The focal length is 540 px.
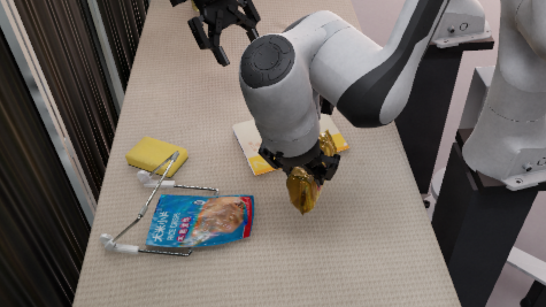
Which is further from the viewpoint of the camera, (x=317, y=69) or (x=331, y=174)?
(x=331, y=174)

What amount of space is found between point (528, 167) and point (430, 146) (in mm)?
656

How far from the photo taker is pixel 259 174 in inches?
43.02

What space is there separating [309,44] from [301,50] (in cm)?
1.8

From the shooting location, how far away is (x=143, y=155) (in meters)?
1.111

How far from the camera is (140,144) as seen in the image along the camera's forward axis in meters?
1.137

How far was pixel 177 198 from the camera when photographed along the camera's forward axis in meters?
1.028

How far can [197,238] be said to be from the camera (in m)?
0.958

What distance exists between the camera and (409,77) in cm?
65.4

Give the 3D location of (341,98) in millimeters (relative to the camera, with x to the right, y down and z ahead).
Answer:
(85, -68, 664)

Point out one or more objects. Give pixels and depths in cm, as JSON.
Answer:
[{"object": "blue snack bag", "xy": [208, 227], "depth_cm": 96.9}, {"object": "silver wire stand", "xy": [147, 181], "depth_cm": 107.5}, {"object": "gold biscuit bag", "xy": [305, 189], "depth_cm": 89.3}]

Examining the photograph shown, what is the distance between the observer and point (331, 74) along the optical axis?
66.7 centimetres

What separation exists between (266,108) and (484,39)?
954 millimetres

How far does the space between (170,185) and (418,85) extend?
78.1 cm

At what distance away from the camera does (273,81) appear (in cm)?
63.2

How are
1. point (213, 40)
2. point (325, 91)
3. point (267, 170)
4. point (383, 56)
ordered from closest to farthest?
point (383, 56)
point (325, 91)
point (213, 40)
point (267, 170)

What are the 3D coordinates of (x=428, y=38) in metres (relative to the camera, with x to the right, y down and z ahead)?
(0.188, -0.139, 0.647)

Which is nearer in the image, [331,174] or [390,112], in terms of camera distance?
[390,112]
